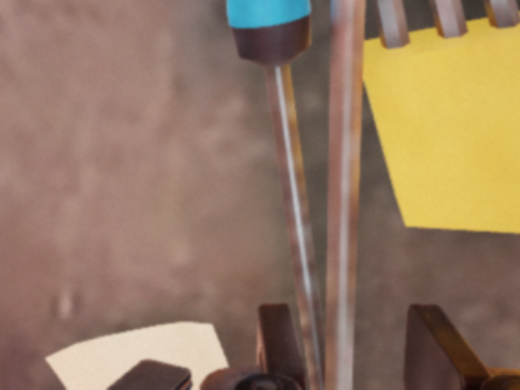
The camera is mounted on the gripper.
> If the gripper were to line up with the spot at 171,355, would it shift left or right?
Left.
> distance gripper fingertips→the spot at 188,325?
4.2 cm.
> how far is the spot at 105,341 in front of gripper along the direction its pointing
2.3 cm.
> Work out how far left or right the spot at 105,341 is from the claw.
5.9 cm to the left.
